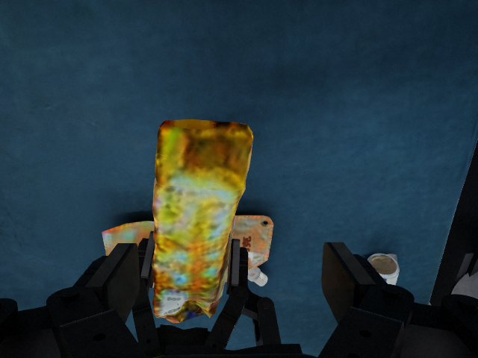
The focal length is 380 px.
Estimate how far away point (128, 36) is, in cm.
29.9
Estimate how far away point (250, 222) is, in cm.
40.1
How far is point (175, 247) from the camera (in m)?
0.248
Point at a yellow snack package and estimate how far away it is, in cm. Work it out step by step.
Pixel: (200, 256)
Edges: (153, 218), (234, 225)
Span in the image = √((234 - 153)² + (225 - 218)²) = 81 px
Real span ≈ 5.1 cm
Distance = focal length · real span / span in the image = 380 · 5.1 / 81 = 23.9 cm
